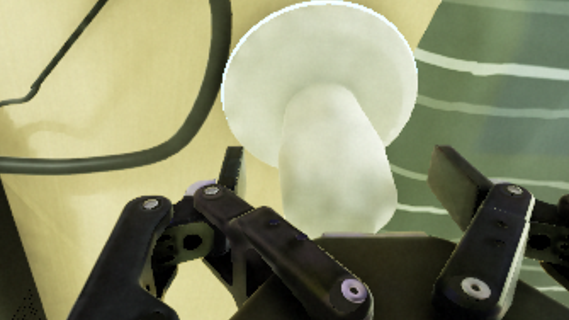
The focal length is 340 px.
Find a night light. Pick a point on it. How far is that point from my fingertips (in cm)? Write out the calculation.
Where the fingertips would meet: pixel (334, 153), depth: about 16.9 cm
Night light: pixel (342, 57), depth: about 18.7 cm
Forward = object depth - fingertip depth = 18.7 - 16.9 = 1.8 cm
Right of the fingertips: about 0.8 cm
Down from the fingertips: about -5.2 cm
Distance = sqrt(forward^2 + right^2 + down^2) = sqrt(1.8^2 + 0.8^2 + (-5.2)^2) = 5.6 cm
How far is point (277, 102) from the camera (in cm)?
20.3
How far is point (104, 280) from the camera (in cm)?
7.7
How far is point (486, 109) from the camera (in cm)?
91.7
